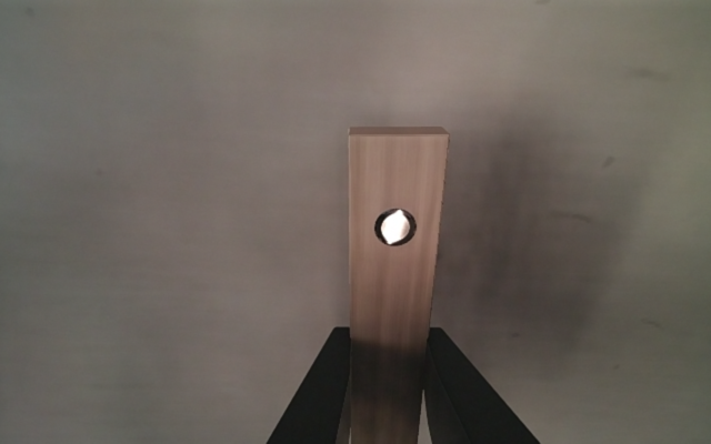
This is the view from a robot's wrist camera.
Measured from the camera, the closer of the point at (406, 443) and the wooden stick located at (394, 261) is the wooden stick located at (394, 261).
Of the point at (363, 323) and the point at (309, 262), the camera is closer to the point at (363, 323).
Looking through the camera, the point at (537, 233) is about 0.117 m away.
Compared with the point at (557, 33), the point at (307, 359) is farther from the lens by 0.042 m.
